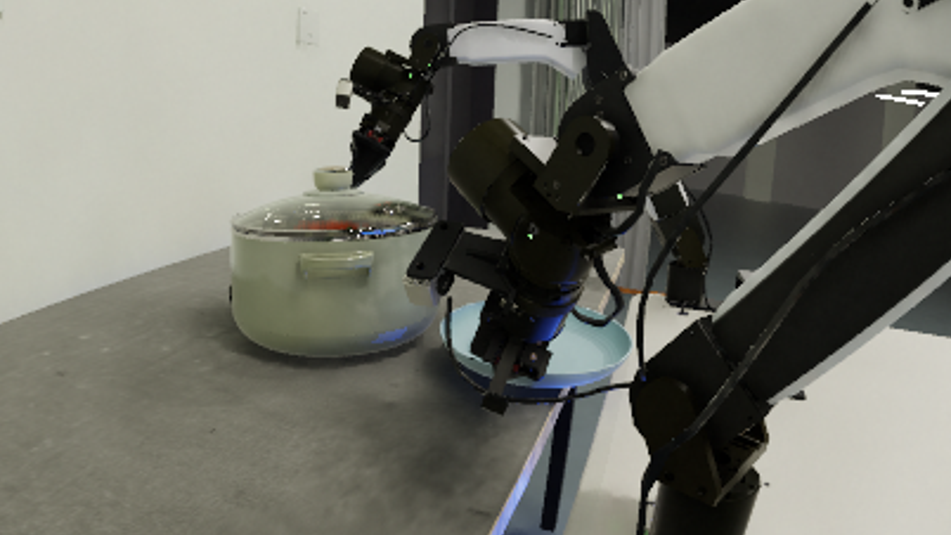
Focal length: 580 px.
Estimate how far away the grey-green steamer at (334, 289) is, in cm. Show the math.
Real size ≈ 12.3 cm
Edge pixels: (332, 236), (338, 357)
Apparent size = sqrt((338 - 332)^2 + (357 - 236)^2) = 121 px
Distance from the camera = focal length * real size / apparent size = 580 * 12.3 / 121 = 59.0 cm
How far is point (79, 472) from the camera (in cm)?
38.0
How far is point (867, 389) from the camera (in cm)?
55.5
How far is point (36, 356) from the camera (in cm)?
57.9
